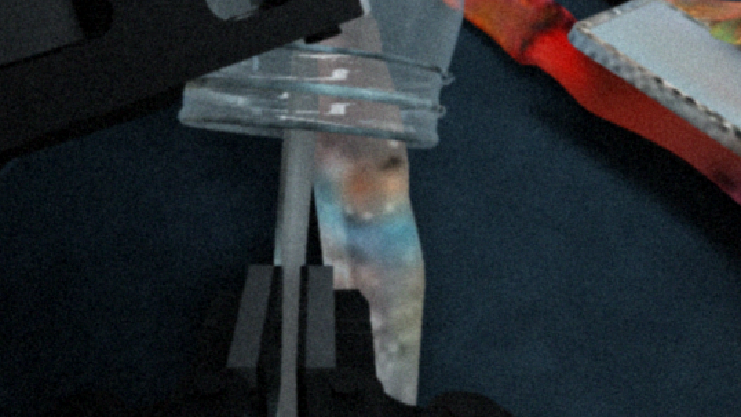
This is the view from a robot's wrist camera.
How far do the fingertips need to slide left or right to match up with the orange lanyard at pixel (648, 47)? No need to be exact. Just about 8 centimeters right.
What's the image-vertical offset of the orange lanyard from the gripper's line in the wrist camera? No need to be exact. Nudge it 5 centimeters up.
2.7 centimeters forward along the gripper axis — would that still leave it short of the orange lanyard? Return a boolean. True
